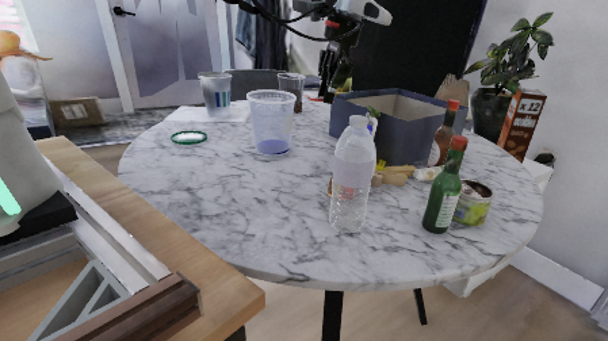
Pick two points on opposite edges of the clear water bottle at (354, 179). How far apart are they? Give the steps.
Actual size: about 6.0 cm
Edges: (333, 177), (370, 182)
Size in the image = sqrt((370 - 333)^2 + (182 - 177)^2) = 37 px
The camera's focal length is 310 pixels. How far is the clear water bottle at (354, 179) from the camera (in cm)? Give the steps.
Distance = focal length * actual size / size in the image = 310 * 6.0 / 37 = 50.3 cm
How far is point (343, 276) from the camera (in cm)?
45.2
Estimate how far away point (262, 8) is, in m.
0.421
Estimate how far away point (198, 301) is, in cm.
30.5
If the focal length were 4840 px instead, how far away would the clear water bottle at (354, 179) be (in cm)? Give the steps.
Distance = focal length * actual size / size in the image = 4840 * 6.0 / 37 = 784.9 cm
